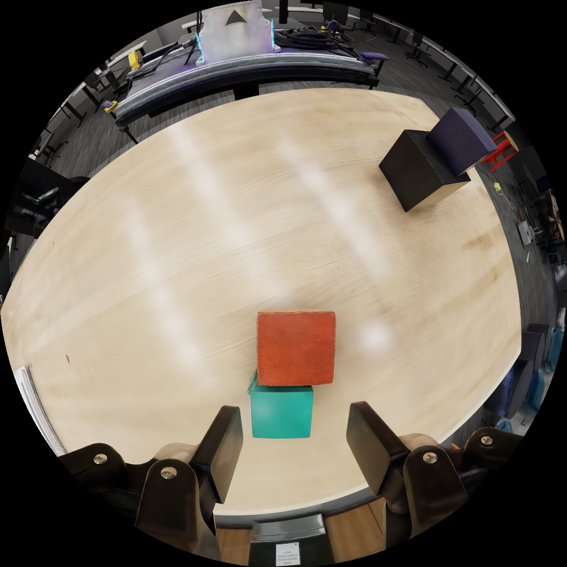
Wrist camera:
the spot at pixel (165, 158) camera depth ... 18.3 centimetres
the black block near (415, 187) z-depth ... 15.0 centimetres
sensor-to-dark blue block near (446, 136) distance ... 9.7 centimetres
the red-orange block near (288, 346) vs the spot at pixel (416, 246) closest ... the red-orange block near (288, 346)
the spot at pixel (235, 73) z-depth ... 21.0 centimetres
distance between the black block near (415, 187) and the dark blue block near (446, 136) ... 6.6 centimetres
